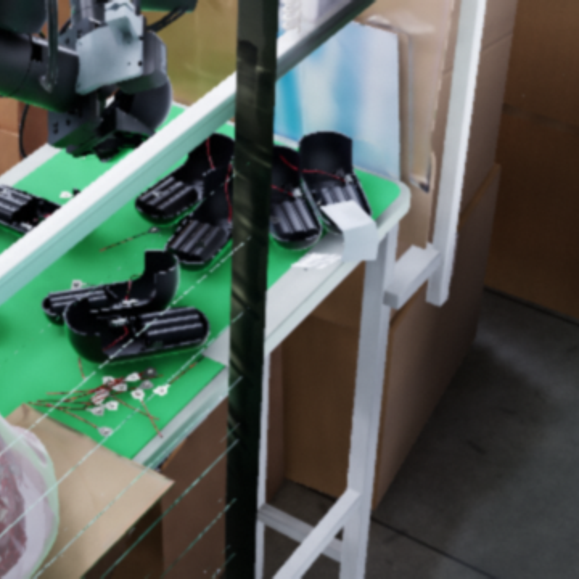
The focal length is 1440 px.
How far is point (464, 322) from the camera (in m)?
2.36
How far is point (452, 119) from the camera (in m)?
1.56
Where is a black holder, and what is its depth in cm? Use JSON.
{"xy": [328, 151], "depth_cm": 158.1}
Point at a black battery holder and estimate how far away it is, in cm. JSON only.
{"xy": [16, 211], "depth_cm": 151.3}
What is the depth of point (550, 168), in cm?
239.0
